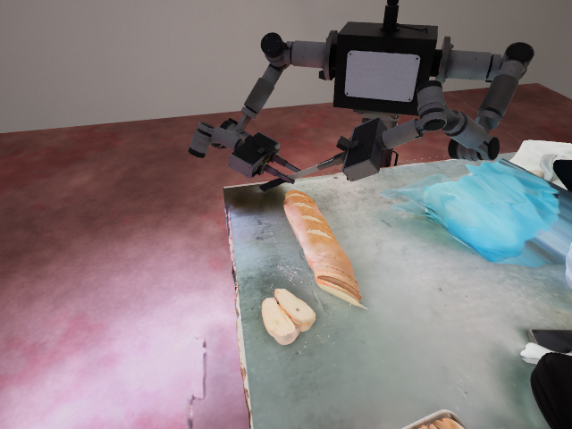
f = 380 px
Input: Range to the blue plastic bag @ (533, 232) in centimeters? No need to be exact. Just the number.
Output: 106
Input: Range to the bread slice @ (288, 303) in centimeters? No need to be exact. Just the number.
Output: 98
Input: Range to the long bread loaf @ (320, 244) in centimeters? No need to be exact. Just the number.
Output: 110
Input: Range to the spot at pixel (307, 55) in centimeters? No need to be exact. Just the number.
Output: 127
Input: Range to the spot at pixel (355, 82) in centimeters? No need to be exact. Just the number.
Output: 122
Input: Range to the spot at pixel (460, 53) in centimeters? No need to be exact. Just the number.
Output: 115
